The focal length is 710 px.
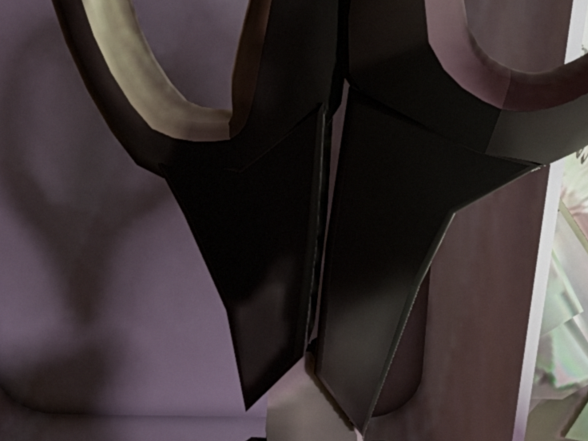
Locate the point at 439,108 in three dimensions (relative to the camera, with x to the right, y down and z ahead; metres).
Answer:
(0.016, -0.012, 0.076)

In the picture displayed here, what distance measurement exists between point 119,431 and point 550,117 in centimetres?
23.6

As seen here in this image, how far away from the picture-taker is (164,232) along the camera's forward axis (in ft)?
0.814

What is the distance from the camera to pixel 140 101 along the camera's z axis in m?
0.083

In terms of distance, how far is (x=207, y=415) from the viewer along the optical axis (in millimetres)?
278

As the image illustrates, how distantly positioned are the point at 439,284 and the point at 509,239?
0.269 feet

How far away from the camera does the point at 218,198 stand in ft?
0.277

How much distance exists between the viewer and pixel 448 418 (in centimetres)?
21.8

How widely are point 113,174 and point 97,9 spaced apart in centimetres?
16.4

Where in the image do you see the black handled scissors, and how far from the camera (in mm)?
(315, 6), 76 mm

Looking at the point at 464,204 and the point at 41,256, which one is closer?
the point at 464,204

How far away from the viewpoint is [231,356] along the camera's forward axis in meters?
0.267

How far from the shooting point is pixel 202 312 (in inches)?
10.25

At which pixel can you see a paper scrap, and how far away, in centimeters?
[586,420], 27.2 centimeters

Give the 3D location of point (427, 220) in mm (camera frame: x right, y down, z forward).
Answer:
(15, 0, 81)

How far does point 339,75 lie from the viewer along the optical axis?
0.080m

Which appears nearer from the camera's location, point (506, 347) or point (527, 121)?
point (527, 121)
